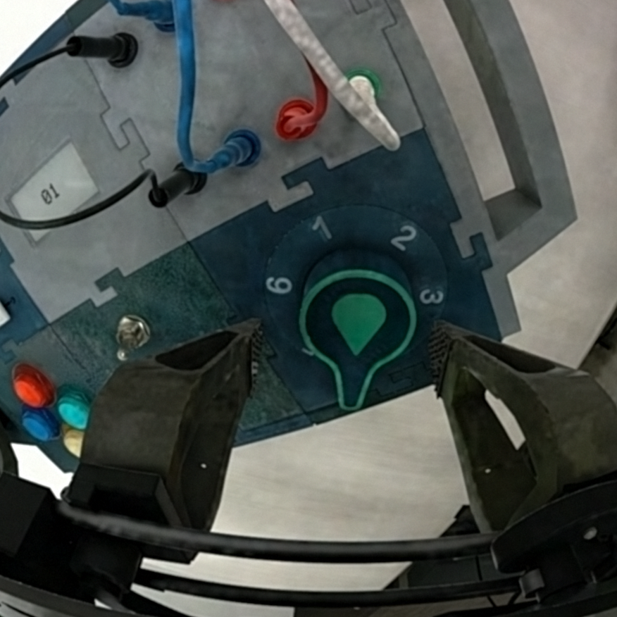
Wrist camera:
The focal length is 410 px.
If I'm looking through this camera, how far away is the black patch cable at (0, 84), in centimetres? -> I'd estimate 7.5 cm.
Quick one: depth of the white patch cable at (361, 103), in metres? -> It's 0.058 m away.
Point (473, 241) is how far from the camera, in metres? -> Estimated at 0.149 m.
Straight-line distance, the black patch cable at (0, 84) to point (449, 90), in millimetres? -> 208 mm or so.
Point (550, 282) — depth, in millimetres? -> Point (550, 282) sits about 249 mm away.
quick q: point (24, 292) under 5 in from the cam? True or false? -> False.
